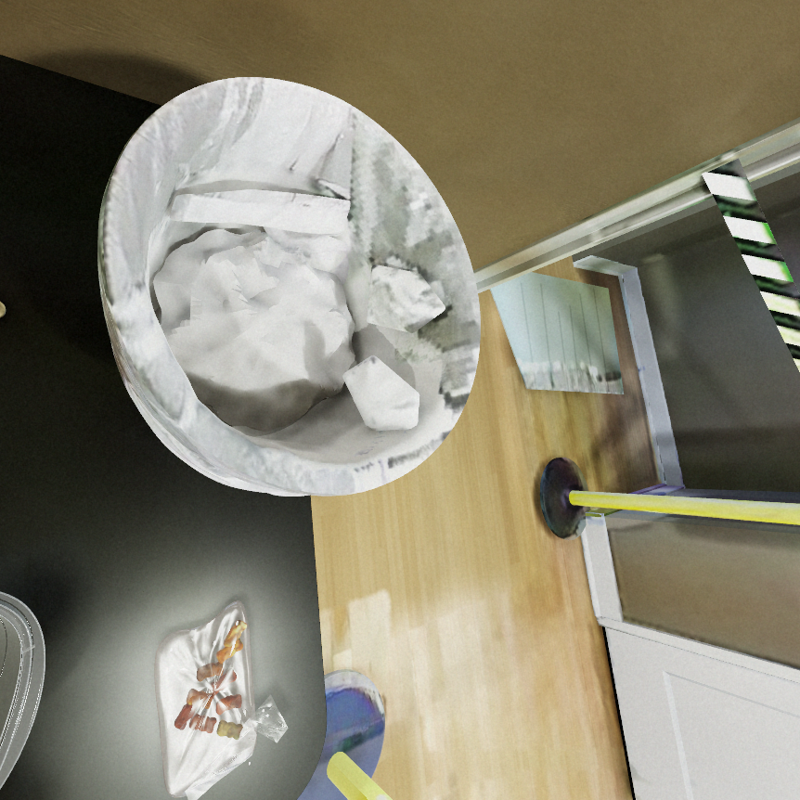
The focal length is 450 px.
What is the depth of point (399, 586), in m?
1.408
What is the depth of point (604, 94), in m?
0.598
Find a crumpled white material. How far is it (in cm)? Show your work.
Location: (264, 312)
Edges: (283, 192), (287, 424)
Size in the image = sqrt((287 - 283)^2 + (424 - 192)^2) = 232 px
Physical size ≈ 18.7 cm
Distance from the camera = focal length * physical size / size in the image = 450 * 18.7 / 232 = 36.3 cm
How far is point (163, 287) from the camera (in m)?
0.344
